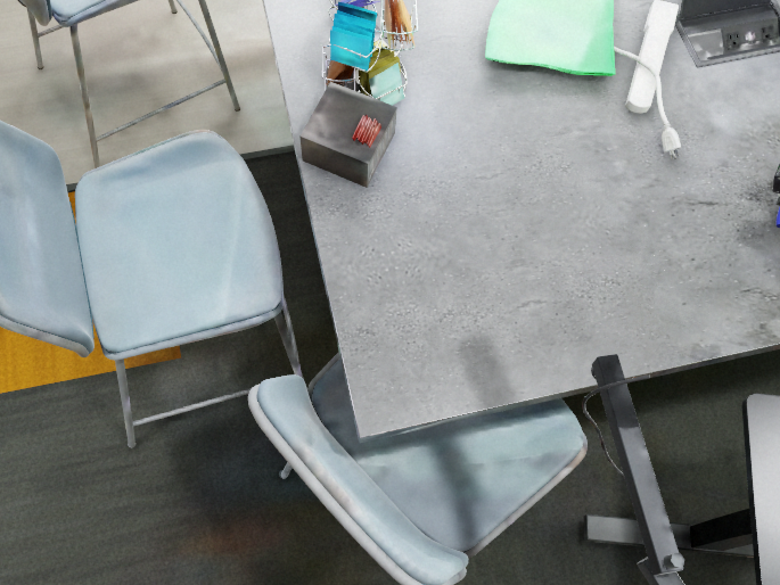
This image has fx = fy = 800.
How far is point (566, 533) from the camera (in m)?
2.135
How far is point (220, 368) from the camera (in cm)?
229.0
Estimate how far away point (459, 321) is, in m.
1.321
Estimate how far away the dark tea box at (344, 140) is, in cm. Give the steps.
True size ≈ 14.8 cm
Endpoints: (331, 172), (364, 94)
Apparent size = √((364 - 331)² + (172 - 94)²) = 85 px
Distance = focal length × true size / apparent size = 800 × 14.8 / 85 = 139.3 cm
